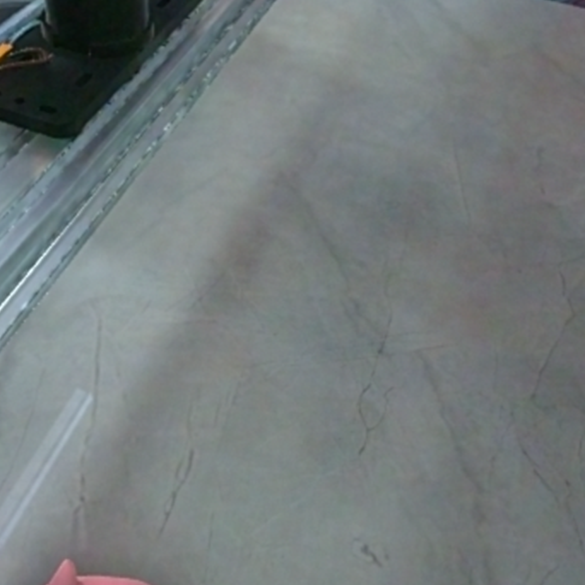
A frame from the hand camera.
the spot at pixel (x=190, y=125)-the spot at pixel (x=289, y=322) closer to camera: The spot at pixel (x=289, y=322)
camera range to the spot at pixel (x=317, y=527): 23.0 centimeters
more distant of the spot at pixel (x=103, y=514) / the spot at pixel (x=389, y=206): The spot at pixel (x=389, y=206)
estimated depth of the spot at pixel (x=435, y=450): 25.7 centimeters
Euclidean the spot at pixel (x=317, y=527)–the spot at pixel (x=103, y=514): 7.7 centimeters
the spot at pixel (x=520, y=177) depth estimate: 38.3 centimeters
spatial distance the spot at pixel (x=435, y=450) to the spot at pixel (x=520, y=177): 19.9 centimeters
